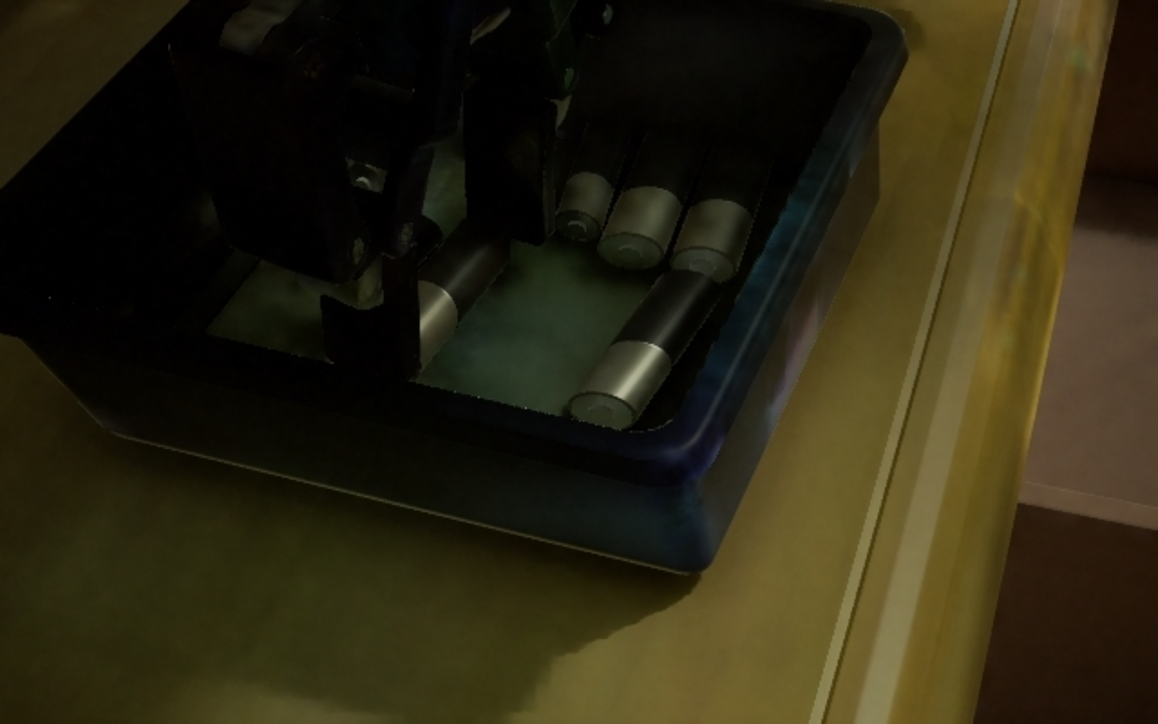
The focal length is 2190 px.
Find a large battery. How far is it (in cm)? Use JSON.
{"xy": [661, 161], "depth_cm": 53.8}
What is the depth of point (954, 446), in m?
0.488
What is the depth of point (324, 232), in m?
0.416
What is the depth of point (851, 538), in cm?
46.2
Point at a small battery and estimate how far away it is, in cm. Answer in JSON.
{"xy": [594, 198], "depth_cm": 53.2}
